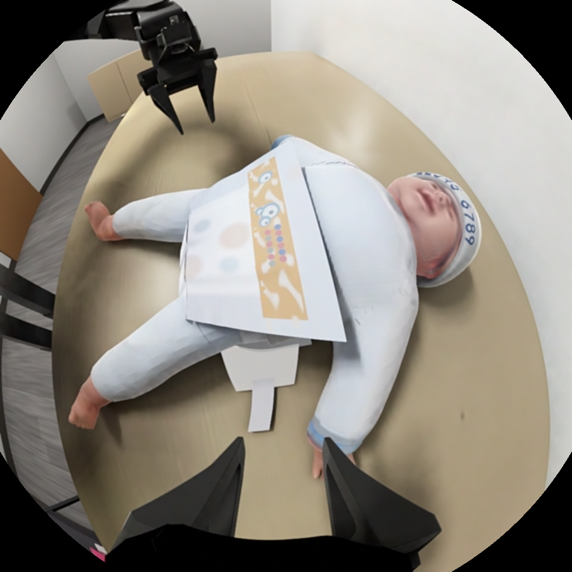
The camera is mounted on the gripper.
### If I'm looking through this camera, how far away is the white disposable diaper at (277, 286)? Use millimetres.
149 millimetres

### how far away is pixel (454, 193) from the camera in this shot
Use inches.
6.4 inches

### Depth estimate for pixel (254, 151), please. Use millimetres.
340 millimetres

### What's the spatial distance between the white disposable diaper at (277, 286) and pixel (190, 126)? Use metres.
0.471 metres

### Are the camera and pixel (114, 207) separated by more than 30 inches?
No

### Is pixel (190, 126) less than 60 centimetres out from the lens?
Yes

